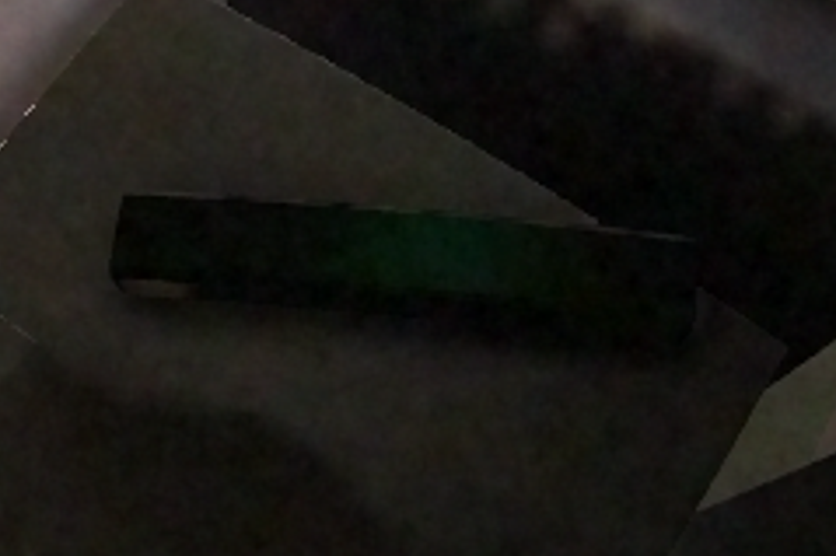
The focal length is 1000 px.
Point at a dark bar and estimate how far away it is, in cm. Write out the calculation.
Position in the image: (246, 243)
Opposite edges: (115, 237), (695, 288)
Size in pixels = √((695 − 115)² + (288 − 237)²) = 582 px
True size ≈ 11.2 cm
Depth = focal length × true size ÷ size in pixels = 1000 × 11.2 ÷ 582 = 19.2 cm
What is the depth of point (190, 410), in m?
0.194
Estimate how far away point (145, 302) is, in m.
0.199
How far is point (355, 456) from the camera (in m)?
0.191
